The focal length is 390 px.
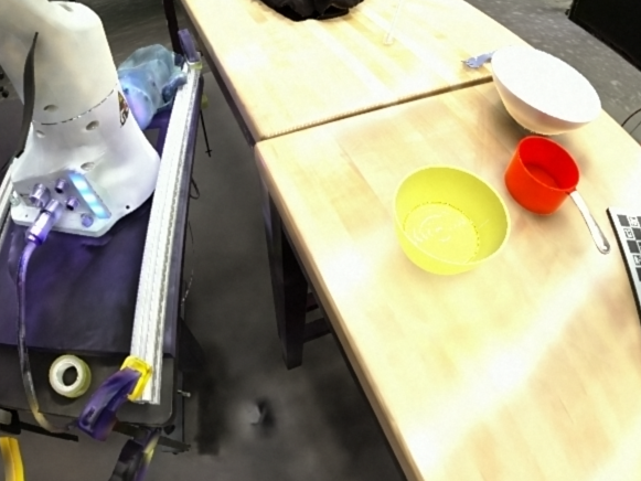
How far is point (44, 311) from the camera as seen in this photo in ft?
1.20

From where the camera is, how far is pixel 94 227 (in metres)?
0.40

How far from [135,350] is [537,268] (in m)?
0.42

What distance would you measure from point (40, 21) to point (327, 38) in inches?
19.64

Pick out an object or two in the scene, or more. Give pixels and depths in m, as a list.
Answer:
- black cloth (297, 1): 0.623 m
- red measuring cup (554, 168): 0.446 m
- yellow bowl (466, 232): 0.400 m
- tape roll (59, 372): 0.341 m
- white bowl (537, 94): 0.524 m

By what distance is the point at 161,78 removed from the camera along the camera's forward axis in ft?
1.77

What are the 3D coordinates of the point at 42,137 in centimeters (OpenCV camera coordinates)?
(-29.0, -9.9, 32.8)

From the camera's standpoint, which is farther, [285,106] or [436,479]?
[285,106]

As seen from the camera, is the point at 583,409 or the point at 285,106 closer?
the point at 583,409

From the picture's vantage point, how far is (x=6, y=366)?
1.113 feet

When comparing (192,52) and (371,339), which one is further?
(192,52)

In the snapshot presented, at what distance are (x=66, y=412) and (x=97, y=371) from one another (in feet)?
0.20

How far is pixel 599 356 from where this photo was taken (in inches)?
13.02

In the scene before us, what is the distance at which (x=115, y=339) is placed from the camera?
0.36 meters

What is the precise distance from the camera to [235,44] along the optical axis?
0.60 metres

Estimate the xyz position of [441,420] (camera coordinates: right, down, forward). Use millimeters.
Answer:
(105, 155, 304)

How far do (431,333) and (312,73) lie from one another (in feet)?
1.36

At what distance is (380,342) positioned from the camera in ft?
1.12
